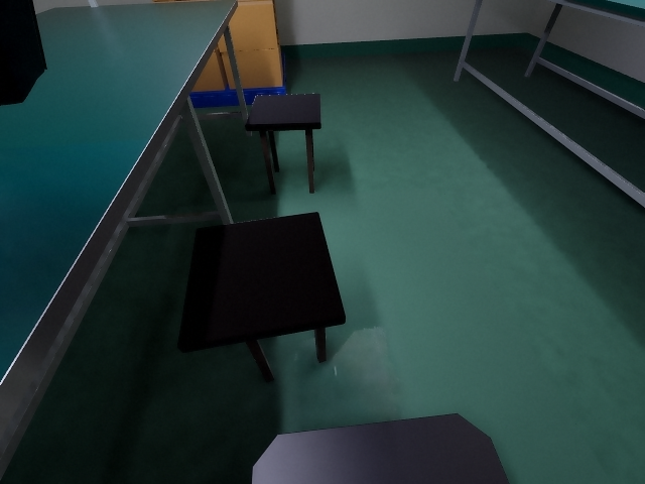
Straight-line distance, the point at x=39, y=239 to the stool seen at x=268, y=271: forty-four centimetres.
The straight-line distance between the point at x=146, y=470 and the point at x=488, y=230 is one hundred seventy-seven centimetres.
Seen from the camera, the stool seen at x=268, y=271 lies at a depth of seventy-six centimetres.
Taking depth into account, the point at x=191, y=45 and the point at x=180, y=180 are one hundred three centimetres apart.
